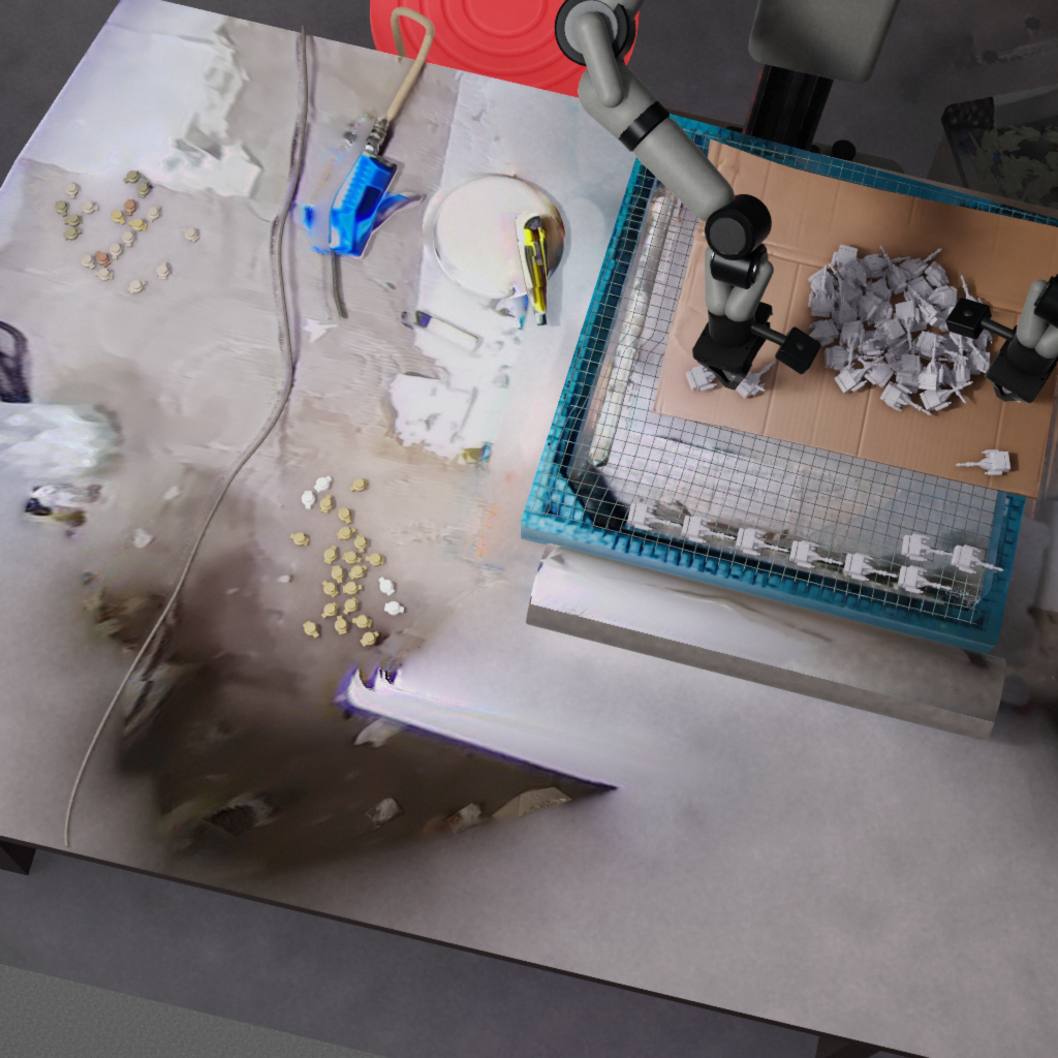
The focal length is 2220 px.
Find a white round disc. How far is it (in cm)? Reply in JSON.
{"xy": [464, 245], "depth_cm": 296.1}
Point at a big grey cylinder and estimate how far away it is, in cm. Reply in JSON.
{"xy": [661, 627], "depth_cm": 270.9}
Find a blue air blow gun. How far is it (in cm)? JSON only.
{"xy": [367, 203], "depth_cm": 296.8}
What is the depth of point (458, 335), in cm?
292.2
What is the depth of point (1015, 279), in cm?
292.9
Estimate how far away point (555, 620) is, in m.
2.726
